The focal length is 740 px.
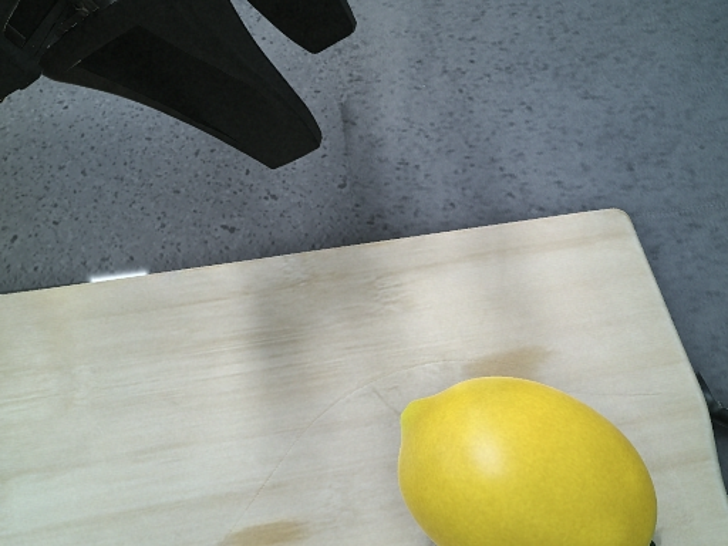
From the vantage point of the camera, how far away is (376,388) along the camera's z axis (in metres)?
0.29

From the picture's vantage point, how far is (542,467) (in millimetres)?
215

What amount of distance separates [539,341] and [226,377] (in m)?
0.13

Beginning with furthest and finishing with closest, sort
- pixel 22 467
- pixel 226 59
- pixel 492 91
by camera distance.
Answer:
pixel 492 91, pixel 22 467, pixel 226 59

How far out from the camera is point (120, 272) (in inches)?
13.16

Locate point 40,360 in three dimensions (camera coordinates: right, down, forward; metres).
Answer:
(-0.128, 0.035, 0.293)

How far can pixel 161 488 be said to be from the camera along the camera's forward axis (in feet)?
0.89

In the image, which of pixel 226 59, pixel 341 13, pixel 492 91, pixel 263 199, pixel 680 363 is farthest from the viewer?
pixel 492 91

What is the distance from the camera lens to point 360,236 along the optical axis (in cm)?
34.6

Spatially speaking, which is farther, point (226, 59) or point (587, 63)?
point (587, 63)

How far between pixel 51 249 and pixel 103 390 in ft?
0.28

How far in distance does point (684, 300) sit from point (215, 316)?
8.22 inches

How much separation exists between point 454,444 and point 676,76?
0.28 meters

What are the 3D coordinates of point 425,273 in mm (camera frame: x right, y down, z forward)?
(26, 0, 316)

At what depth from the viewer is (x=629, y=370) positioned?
0.975 feet

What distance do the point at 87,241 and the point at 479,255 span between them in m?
0.18

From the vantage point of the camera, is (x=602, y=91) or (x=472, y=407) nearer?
(x=472, y=407)

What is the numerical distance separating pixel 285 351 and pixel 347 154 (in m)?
0.12

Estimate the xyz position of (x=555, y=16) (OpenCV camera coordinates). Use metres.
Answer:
(0.108, -0.145, 0.418)

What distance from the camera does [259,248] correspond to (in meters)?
0.34

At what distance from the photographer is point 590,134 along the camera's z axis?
0.38 meters

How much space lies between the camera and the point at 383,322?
30.5 centimetres

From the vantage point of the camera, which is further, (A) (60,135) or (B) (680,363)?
(A) (60,135)
